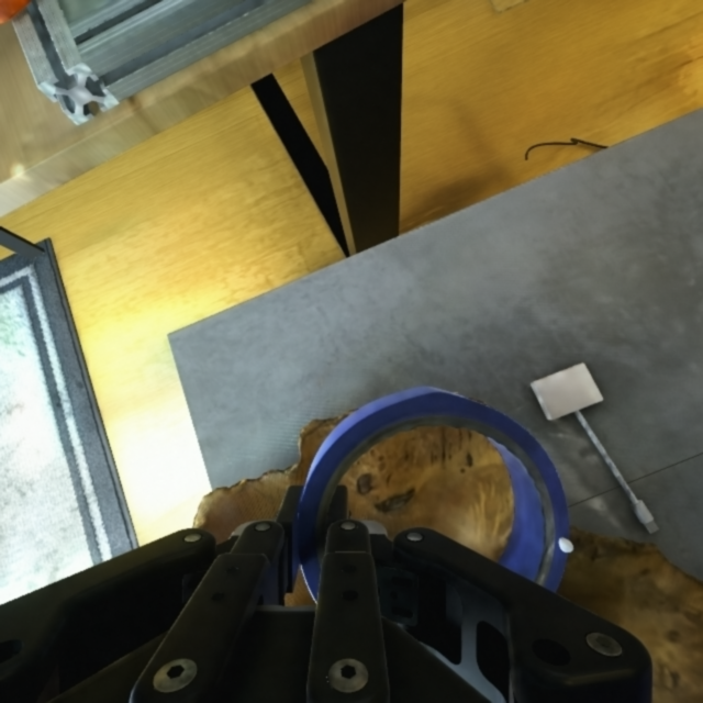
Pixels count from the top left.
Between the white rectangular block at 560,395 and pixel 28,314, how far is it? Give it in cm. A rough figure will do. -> Around 145 centimeters, point to point.
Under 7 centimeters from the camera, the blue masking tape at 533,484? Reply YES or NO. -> NO
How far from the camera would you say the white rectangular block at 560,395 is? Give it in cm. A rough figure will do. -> Looks like 27 centimeters.
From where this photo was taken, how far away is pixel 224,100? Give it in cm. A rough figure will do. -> I'd estimate 129 centimeters.
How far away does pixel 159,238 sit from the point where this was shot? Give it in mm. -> I'd estimate 1213 millimeters.
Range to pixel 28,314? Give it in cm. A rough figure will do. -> 120 centimeters.
